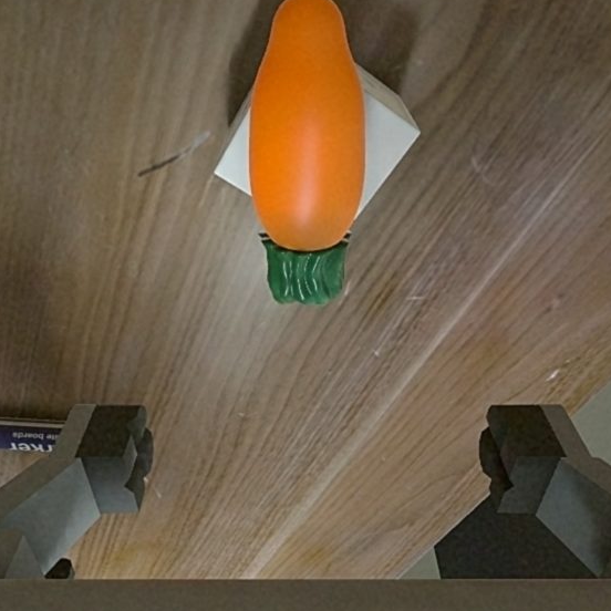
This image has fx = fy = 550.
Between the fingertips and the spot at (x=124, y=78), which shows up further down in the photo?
the fingertips
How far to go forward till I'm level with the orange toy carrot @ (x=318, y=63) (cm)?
about 7.6 centimetres
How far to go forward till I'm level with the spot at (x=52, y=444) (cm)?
about 14.0 centimetres
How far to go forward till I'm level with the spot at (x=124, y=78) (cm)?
about 15.9 centimetres
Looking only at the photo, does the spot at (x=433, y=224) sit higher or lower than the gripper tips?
higher
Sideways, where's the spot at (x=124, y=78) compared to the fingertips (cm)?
7.5 centimetres left
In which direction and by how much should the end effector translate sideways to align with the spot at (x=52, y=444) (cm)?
15.1 centimetres left
